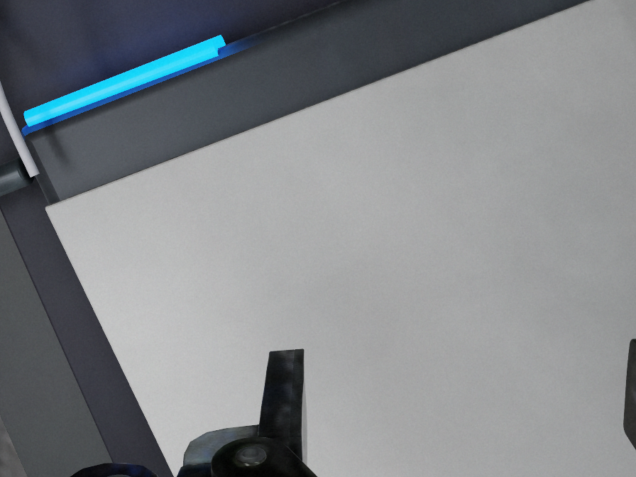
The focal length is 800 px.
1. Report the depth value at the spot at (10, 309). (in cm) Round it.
It's roughly 43 centimetres from the lens.
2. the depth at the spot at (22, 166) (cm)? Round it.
Looks like 28 centimetres.
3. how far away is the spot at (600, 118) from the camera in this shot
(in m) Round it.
It's 0.27 metres away.
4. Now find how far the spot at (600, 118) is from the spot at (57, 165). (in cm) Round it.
About 18 centimetres, straight-line.
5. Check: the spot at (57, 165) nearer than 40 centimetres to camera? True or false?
True.
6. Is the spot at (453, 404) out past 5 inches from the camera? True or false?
True.
